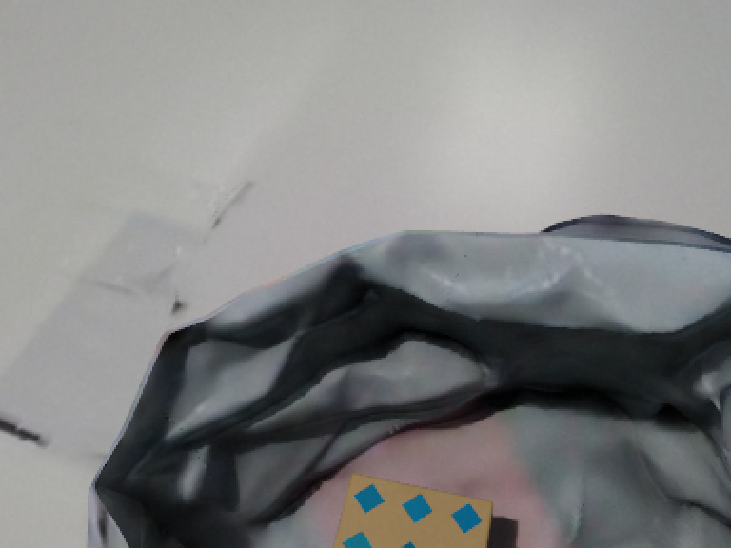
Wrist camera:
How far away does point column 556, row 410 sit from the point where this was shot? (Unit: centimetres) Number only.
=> 39.9
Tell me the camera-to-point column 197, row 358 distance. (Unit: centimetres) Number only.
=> 29.9
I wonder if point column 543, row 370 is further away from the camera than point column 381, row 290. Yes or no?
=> yes
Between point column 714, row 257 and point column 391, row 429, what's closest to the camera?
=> point column 714, row 257
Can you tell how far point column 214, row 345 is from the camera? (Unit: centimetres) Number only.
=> 30.0
